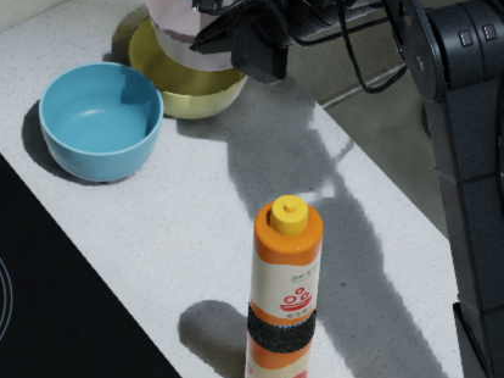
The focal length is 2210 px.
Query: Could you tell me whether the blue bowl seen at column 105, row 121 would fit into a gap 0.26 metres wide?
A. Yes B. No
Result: A.
